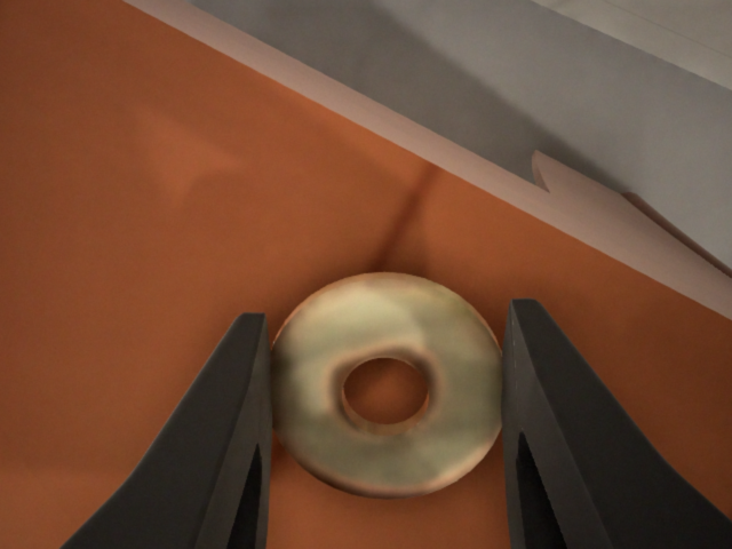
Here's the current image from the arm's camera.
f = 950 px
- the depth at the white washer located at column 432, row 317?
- 11.1 centimeters
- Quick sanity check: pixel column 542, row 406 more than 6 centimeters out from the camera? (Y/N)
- Y
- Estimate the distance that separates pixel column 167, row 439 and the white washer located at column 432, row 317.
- 3.8 centimeters
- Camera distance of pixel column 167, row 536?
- 7.3 centimeters
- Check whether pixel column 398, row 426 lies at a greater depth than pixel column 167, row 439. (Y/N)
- Y
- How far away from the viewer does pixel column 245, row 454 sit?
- 9.4 centimeters
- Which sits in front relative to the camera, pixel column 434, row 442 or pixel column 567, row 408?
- pixel column 567, row 408
